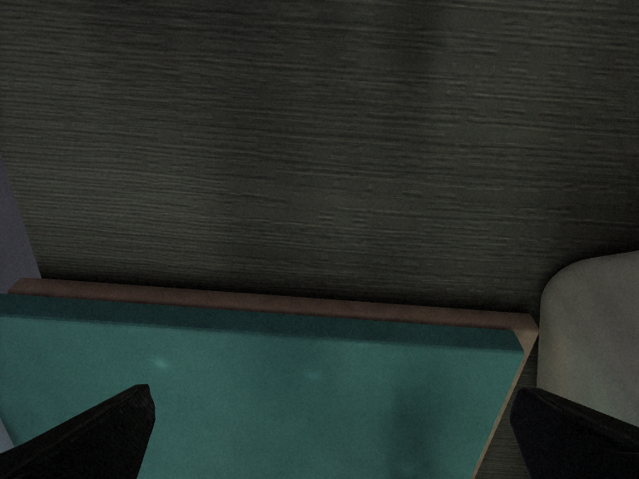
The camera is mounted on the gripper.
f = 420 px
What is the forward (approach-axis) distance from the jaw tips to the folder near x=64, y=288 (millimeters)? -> 117
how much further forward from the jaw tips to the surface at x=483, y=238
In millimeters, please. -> 125
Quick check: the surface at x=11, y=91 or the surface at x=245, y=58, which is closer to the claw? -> surface at x=245, y=58
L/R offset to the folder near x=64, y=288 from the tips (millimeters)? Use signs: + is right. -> -154
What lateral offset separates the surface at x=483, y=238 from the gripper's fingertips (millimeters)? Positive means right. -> +86
